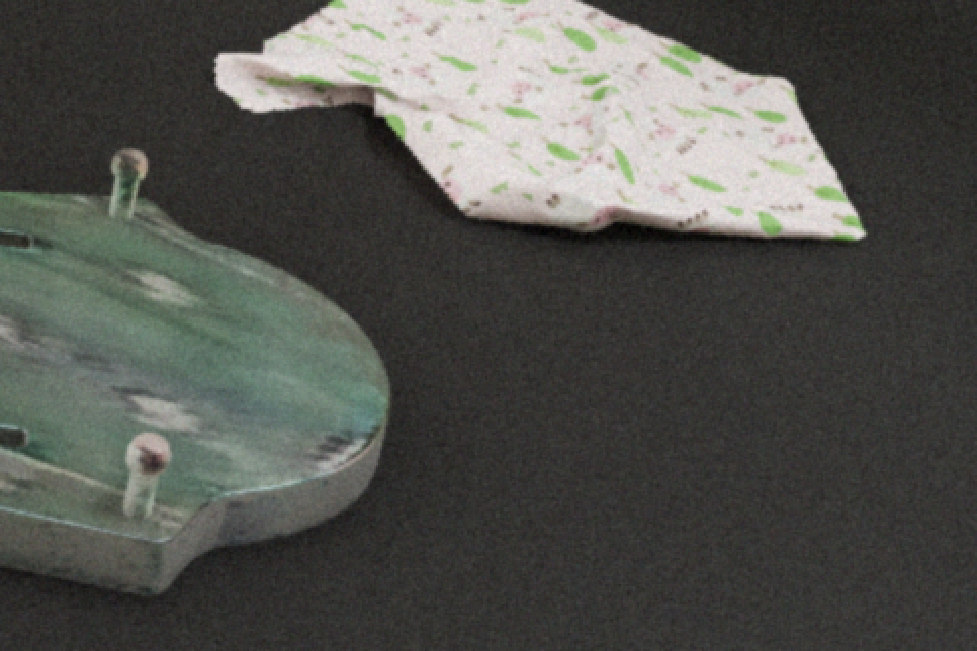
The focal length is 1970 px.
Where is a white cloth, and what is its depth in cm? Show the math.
Location: (456, 39)
Endpoints: (307, 18), (855, 240)
Apparent size = sqrt((855 - 307)^2 + (240 - 18)^2) = 591 px
Physical size: about 27.0 cm
Distance = focal length * physical size / apparent size = 1970 * 27.0 / 591 = 90.0 cm
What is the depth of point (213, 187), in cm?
75.8
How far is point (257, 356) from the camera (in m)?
0.633
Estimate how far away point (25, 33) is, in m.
0.821
